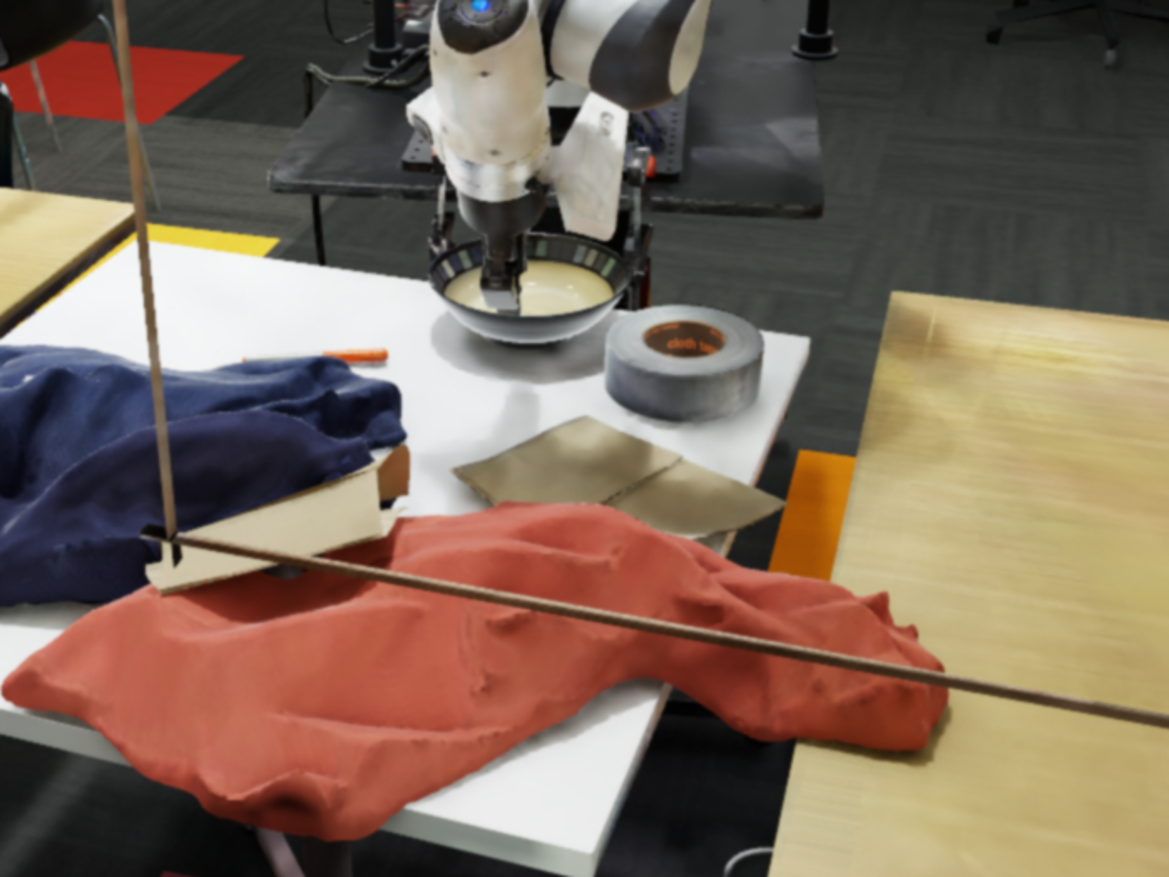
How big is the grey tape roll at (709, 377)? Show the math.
Actual size ≈ 14.2 cm
Opposite edges: (605, 360), (762, 366)
Apparent size = √((762 − 605)² + (366 − 360)²) = 157 px
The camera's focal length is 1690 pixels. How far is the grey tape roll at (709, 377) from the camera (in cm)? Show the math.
Depth = focal length × actual size ÷ apparent size = 1690 × 14.2 ÷ 157 = 152.9 cm
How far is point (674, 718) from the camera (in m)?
2.279
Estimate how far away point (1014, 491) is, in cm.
141.5
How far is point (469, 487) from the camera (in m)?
1.423
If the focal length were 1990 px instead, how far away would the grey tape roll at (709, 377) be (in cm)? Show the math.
Depth = focal length × actual size ÷ apparent size = 1990 × 14.2 ÷ 157 = 180.0 cm
